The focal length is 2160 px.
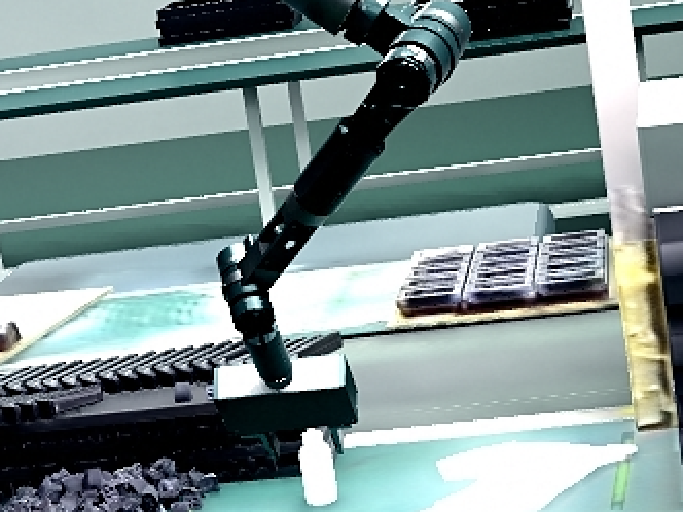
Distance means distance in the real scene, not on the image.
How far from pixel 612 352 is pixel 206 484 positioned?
0.677m

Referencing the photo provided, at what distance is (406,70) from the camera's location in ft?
6.937

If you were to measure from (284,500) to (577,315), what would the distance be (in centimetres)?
81.0

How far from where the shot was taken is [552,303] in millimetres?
3305

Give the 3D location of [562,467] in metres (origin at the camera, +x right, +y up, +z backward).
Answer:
(0.261, -0.250, -2.556)

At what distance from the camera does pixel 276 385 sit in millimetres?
2401

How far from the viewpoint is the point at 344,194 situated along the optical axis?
220.9 centimetres

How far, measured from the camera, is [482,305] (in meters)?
3.319

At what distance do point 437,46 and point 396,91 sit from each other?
61 millimetres

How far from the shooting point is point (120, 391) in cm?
280.8

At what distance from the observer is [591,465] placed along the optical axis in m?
2.563

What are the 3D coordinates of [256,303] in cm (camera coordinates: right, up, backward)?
(-9.1, -5.0, -229.6)

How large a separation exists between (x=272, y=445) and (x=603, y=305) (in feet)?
2.943

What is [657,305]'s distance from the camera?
8.665 ft
